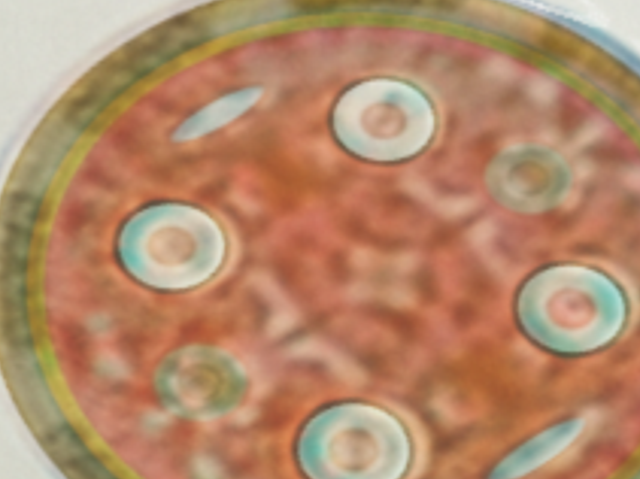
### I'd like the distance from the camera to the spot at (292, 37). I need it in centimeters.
22.9 cm

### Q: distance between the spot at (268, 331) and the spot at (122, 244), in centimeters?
1.5 cm

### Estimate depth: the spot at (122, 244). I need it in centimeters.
21.6 cm

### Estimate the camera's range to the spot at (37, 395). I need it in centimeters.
20.5 cm

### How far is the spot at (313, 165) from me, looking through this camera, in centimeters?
22.2 cm

